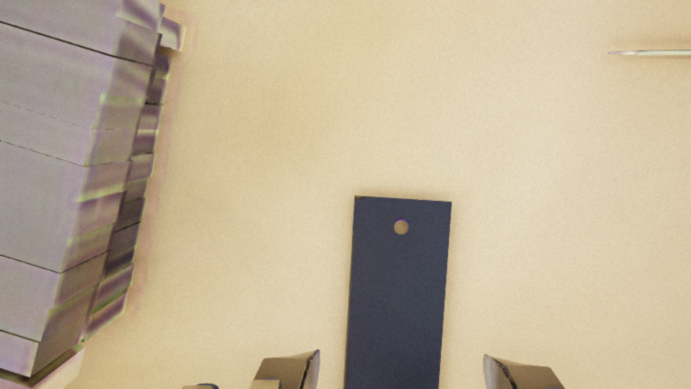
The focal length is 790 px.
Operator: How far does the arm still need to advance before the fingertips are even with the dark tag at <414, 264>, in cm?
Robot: Approximately 2.8cm.
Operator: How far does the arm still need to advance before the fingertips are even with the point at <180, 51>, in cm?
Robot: Approximately 3.1cm.
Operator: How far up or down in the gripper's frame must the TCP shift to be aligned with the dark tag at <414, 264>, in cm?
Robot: 2.3cm up.
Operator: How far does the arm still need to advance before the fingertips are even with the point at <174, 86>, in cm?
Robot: Approximately 3.1cm.
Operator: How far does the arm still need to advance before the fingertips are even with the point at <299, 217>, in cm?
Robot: Approximately 3.1cm.
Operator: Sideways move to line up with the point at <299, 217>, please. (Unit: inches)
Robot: 1.3in left.
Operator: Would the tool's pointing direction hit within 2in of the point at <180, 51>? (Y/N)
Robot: N.
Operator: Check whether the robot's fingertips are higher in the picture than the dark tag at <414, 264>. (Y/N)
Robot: N.
